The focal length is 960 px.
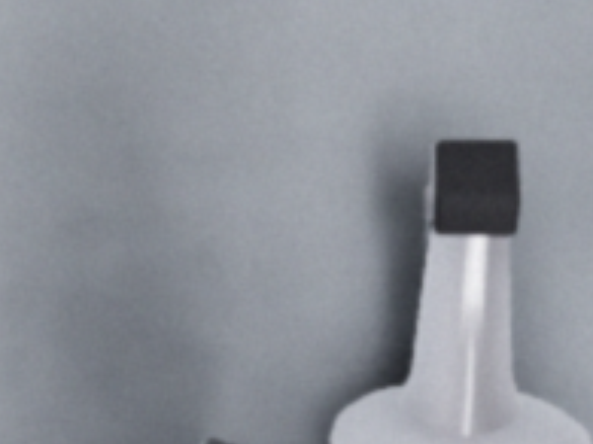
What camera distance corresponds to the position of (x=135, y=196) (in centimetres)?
13.9

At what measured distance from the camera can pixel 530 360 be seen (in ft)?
0.488

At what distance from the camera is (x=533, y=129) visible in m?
0.149

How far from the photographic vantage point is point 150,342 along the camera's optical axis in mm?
140

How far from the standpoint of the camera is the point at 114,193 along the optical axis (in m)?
0.139

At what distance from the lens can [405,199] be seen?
14.6cm

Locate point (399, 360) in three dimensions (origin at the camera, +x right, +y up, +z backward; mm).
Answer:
(15, -21, -146)

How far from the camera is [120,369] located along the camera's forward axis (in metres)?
0.139

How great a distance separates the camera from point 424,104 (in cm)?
14.6

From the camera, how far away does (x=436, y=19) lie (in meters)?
0.146
